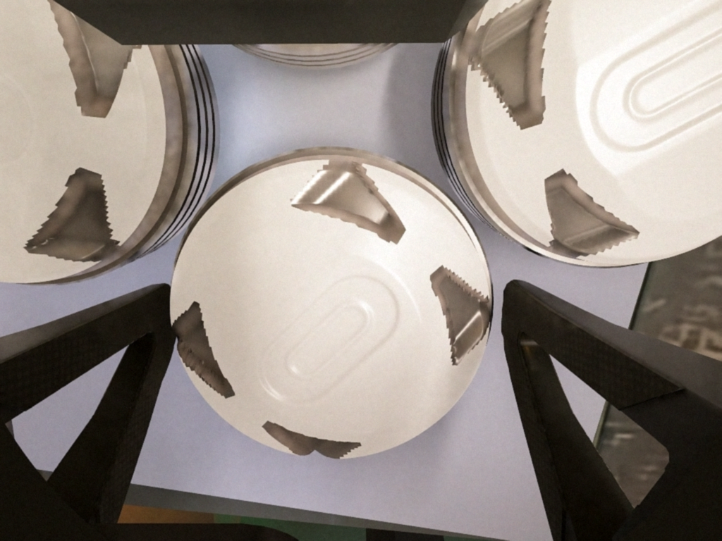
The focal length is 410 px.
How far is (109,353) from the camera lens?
0.086 metres

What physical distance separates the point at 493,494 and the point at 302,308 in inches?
4.82

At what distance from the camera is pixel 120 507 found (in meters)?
0.091

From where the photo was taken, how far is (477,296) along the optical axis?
0.310 feet

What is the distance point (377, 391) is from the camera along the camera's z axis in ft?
0.307

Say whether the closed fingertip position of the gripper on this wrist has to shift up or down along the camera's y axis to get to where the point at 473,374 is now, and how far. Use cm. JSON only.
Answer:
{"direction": "down", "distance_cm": 1.8}

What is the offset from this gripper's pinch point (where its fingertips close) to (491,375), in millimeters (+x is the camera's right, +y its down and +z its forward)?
(52, 29, 27)

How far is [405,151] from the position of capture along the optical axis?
0.399 feet

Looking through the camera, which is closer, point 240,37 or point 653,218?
point 240,37

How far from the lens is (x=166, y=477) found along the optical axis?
0.504ft

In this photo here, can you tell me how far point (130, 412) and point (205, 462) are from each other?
69 mm

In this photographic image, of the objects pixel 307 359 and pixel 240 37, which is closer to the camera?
pixel 240 37

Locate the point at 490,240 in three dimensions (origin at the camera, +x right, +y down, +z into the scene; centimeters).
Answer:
(4.1, -1.0, 12.9)

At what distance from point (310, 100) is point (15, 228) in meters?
0.077

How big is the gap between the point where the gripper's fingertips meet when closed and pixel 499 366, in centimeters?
6.5

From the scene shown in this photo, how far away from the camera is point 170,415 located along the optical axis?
14.6 centimetres

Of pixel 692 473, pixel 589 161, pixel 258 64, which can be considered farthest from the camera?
pixel 258 64

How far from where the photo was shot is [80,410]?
14.6 cm

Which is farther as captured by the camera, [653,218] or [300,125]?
[300,125]

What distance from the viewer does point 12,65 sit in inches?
2.90

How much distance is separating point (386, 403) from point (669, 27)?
3.62 inches

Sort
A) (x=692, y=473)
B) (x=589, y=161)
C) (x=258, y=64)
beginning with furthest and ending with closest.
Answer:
(x=258, y=64)
(x=589, y=161)
(x=692, y=473)

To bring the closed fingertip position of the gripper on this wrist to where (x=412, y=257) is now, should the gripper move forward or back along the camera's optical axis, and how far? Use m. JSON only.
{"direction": "back", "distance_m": 0.029}

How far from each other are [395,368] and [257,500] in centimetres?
10.5

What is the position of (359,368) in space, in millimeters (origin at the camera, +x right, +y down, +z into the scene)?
(0, 22, 91)

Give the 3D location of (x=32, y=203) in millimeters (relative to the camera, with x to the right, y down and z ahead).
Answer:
(-66, -14, 82)
